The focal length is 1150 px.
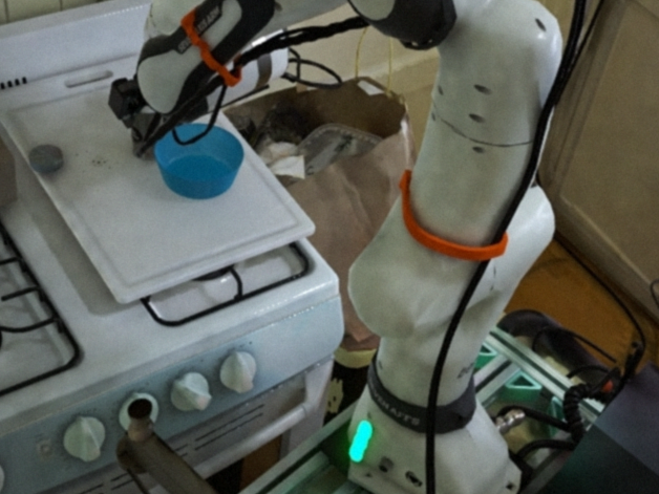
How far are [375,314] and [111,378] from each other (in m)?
0.446

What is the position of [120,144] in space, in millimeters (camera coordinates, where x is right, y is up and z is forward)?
(-294, 145, 1635)

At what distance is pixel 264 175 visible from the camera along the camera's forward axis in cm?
162.2

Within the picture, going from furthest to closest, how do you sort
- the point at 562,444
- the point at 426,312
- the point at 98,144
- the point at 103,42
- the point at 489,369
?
1. the point at 103,42
2. the point at 98,144
3. the point at 489,369
4. the point at 562,444
5. the point at 426,312

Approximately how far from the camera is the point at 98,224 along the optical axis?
1.520m

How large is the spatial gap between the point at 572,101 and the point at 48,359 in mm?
1678

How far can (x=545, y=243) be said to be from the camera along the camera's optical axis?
3.946 ft

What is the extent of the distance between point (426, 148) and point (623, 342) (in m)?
1.846

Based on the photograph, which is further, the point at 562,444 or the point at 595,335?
the point at 595,335

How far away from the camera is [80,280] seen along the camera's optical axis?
4.940 feet

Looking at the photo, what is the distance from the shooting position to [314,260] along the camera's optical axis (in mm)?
1576

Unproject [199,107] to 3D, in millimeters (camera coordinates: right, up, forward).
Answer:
(-141, 152, 1260)

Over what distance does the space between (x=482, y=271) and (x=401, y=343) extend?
17.6 cm

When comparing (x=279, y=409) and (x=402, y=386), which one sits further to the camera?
(x=279, y=409)

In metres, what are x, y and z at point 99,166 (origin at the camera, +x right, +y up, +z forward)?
(-0.316, 0.111, 1.598)

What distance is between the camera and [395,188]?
1837 mm

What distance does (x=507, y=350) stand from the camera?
5.097 ft

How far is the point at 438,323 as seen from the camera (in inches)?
44.23

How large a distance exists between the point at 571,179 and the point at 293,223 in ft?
4.823

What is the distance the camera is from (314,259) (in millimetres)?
1577

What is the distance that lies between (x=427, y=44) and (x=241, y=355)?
642 millimetres

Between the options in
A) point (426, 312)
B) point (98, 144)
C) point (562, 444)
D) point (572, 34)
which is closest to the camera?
point (572, 34)

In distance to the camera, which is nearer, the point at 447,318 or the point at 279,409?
the point at 447,318
